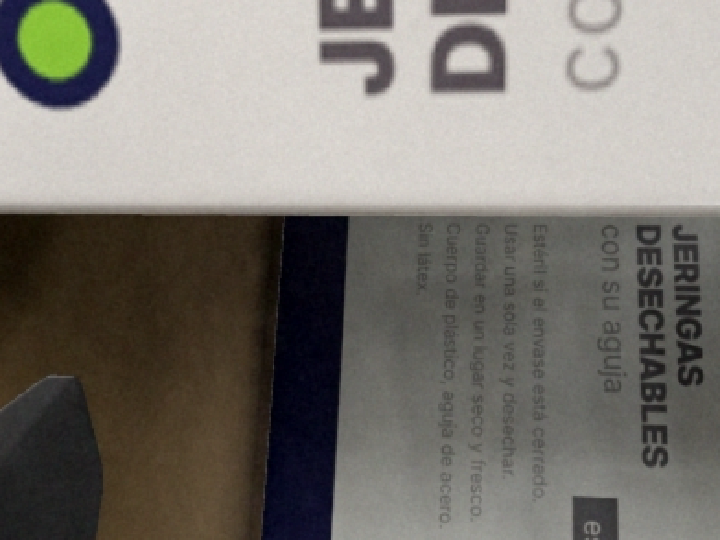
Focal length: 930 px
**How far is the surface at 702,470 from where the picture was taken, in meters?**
Roughly 0.264 m.

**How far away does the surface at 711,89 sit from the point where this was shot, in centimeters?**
That's 8.7 cm.

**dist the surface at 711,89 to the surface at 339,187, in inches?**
Around 1.4 in, point to point.

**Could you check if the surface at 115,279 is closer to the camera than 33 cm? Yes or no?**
Yes

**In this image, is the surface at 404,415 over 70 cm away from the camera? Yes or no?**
No

